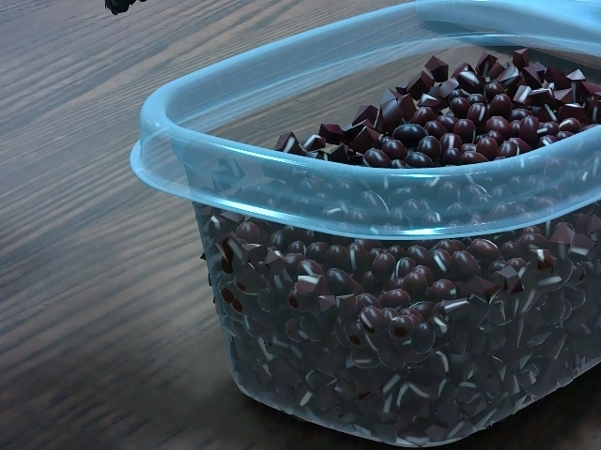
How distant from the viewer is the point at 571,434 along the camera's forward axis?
466mm

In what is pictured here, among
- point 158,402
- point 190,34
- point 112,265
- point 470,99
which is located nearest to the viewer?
point 158,402

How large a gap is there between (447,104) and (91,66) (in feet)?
0.928

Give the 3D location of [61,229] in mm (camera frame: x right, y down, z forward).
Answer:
(-75, 1, 613)

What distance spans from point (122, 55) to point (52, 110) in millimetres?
78

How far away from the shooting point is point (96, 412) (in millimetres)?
487

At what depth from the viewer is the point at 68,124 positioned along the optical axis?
2.358 feet

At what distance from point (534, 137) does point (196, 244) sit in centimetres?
12.5

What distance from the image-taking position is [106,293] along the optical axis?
56.1 cm

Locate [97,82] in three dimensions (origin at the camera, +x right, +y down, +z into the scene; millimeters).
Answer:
(-80, -56, 770)

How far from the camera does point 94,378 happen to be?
0.506m

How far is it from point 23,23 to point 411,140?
38.1 centimetres

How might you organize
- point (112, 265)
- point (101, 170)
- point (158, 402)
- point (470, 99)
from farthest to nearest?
point (101, 170) → point (112, 265) → point (470, 99) → point (158, 402)

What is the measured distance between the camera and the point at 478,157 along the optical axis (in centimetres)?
50.8

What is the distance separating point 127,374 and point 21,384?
0.089 feet

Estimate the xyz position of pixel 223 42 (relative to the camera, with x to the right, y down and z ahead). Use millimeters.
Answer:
(-32, -76, 821)

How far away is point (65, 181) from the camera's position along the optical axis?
657 millimetres

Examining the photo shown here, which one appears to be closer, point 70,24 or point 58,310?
point 58,310

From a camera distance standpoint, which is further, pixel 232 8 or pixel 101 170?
pixel 232 8

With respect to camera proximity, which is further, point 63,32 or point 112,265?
point 63,32

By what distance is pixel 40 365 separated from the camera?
515mm

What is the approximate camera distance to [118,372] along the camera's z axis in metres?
0.509
